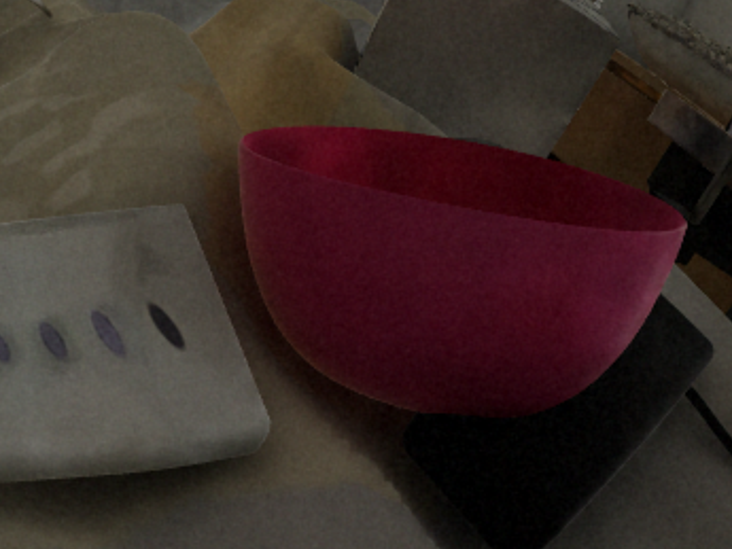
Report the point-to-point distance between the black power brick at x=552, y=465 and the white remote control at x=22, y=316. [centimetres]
12.0
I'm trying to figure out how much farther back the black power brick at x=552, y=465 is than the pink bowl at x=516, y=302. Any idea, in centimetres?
2.3
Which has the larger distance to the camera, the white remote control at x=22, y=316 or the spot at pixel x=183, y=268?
spot at pixel x=183, y=268
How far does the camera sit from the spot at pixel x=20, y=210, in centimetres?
18.7
